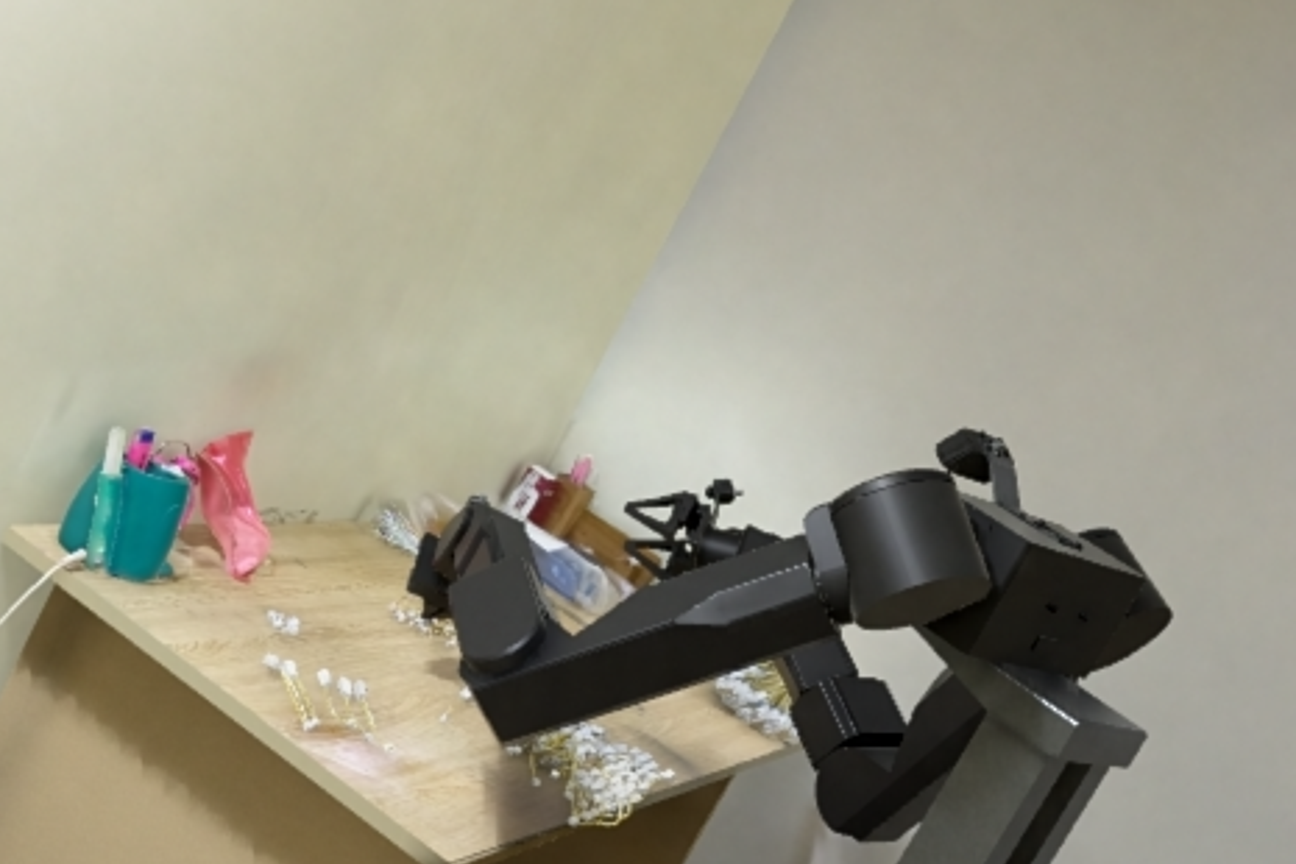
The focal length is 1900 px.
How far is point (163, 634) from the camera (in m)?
1.91
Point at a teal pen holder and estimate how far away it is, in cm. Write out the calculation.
Pixel: (143, 536)
Opposite edges: (69, 502), (178, 529)
Span in pixels = sqrt((178 - 69)^2 + (529 - 502)^2) = 112 px
Actual span: about 11.6 cm
Depth = focal length * actual span / span in pixels = 1900 * 11.6 / 112 = 196.8 cm
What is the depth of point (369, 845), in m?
1.88
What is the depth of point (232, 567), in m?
2.16
